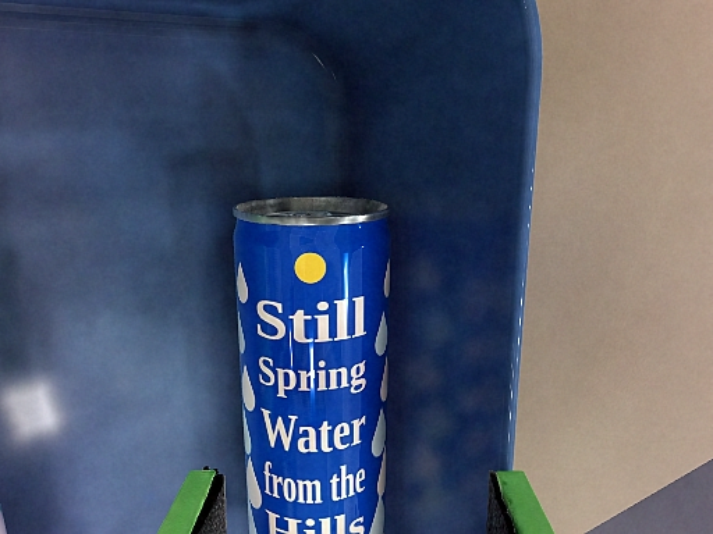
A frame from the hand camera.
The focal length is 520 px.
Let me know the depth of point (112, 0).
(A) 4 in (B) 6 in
B
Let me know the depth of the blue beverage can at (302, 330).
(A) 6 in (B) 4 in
A
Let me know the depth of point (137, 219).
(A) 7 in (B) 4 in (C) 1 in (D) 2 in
A
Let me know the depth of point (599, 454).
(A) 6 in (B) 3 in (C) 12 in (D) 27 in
C
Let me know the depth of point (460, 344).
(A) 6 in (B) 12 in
A
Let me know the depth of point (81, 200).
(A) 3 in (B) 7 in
B
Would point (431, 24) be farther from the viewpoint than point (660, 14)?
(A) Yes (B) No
B
